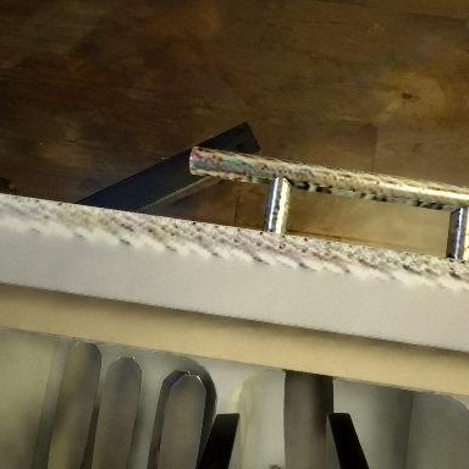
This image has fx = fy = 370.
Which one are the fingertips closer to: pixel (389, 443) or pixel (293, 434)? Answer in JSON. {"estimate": "pixel (293, 434)"}
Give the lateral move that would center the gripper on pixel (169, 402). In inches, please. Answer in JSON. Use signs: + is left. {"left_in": 2.0}
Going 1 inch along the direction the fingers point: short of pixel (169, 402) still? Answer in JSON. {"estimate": true}
